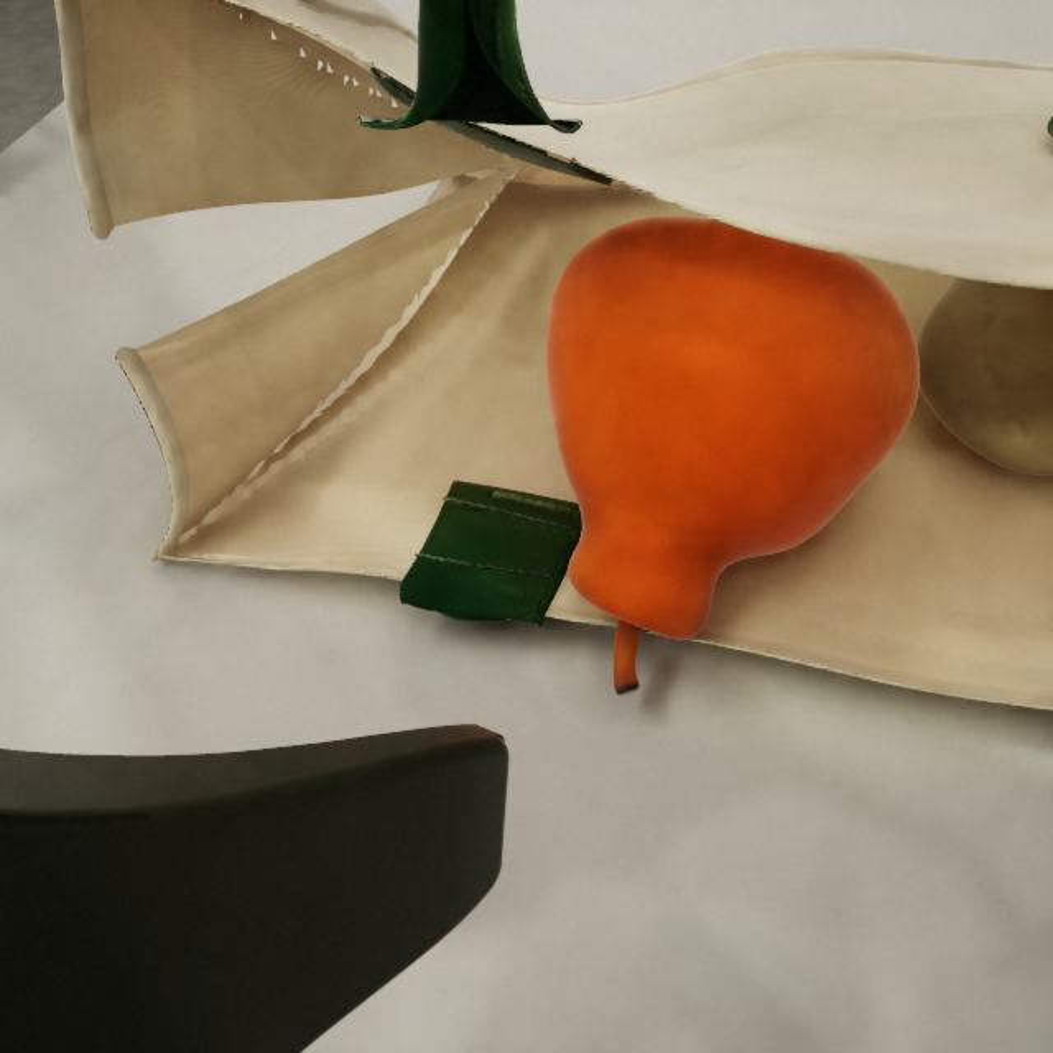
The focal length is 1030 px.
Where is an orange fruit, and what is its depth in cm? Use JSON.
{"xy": [708, 392], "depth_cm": 19.5}
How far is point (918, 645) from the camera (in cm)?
22.5
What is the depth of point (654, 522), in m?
0.21
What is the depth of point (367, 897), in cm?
11.2
